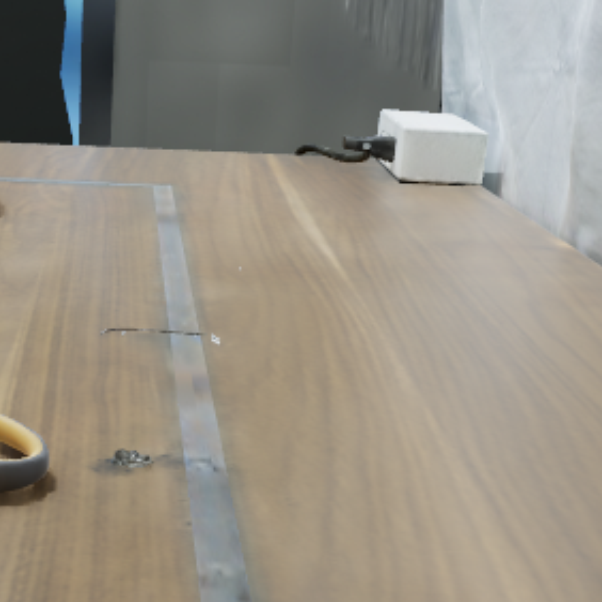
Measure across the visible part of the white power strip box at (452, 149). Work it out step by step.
Physical size ~ 7.5 cm
Opposite edges: (395, 146), (486, 152)
Size in the image = sqrt((486 - 395)**2 + (152 - 146)**2) = 91 px
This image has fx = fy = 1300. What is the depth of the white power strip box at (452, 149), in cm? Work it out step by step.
Depth = focal length * physical size / size in the image = 1300 * 7.5 / 91 = 107.1 cm
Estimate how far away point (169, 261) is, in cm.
77.8
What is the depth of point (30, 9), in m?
2.304
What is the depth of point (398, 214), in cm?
95.8
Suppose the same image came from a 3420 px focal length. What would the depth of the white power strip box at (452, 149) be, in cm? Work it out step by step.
Depth = focal length * physical size / size in the image = 3420 * 7.5 / 91 = 281.9 cm
